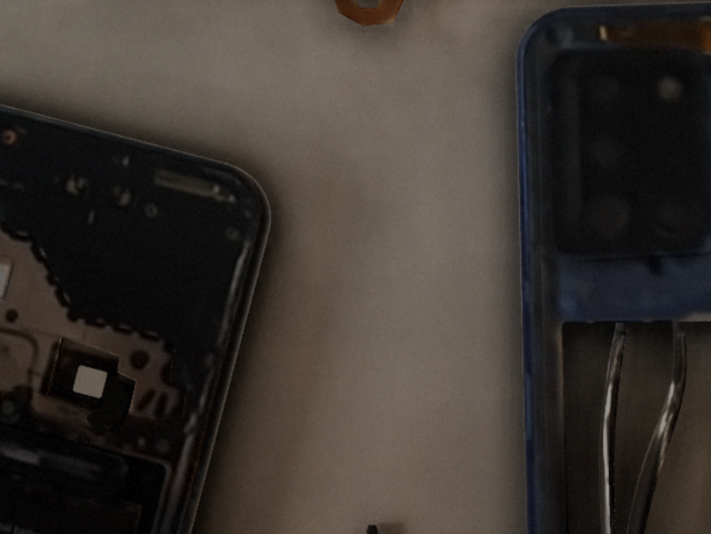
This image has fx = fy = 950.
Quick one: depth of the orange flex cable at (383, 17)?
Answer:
The depth is 5.9 inches.
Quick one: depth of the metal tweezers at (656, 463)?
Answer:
The depth is 6.0 inches.
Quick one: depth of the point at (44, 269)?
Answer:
The depth is 6.0 inches.
